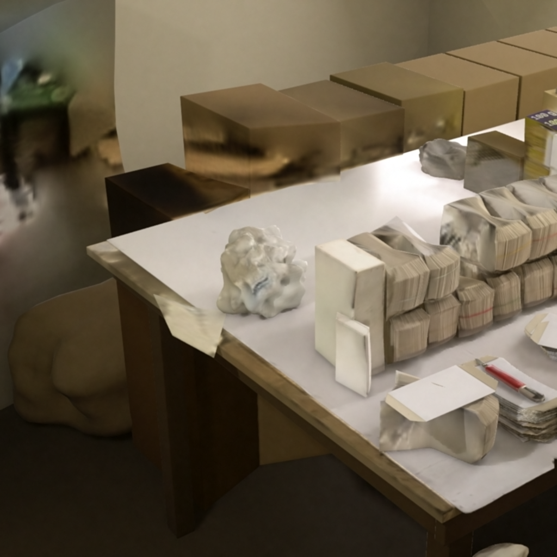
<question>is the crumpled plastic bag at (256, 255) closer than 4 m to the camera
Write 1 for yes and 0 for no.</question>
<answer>1</answer>
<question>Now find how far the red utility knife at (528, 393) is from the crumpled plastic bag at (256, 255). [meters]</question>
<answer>0.64 m</answer>
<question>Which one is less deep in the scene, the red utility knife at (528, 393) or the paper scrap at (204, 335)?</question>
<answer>the red utility knife</answer>
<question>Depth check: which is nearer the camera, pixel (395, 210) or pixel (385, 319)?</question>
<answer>pixel (385, 319)</answer>
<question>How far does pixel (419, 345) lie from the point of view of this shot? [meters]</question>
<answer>2.05 m</answer>
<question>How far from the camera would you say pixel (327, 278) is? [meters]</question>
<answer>2.01 m</answer>
